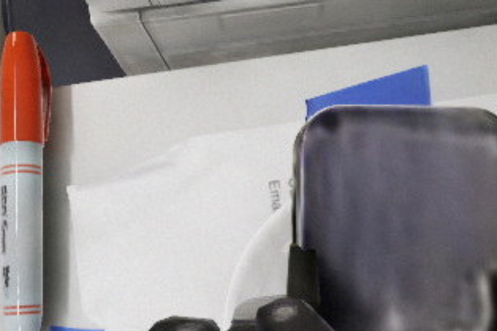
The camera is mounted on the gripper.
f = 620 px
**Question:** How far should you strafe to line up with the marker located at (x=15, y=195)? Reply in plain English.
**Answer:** The left/right displacement of the marker located at (x=15, y=195) relative to the tool tip is 152 mm left.

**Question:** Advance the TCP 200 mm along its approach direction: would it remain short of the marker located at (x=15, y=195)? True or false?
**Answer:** false

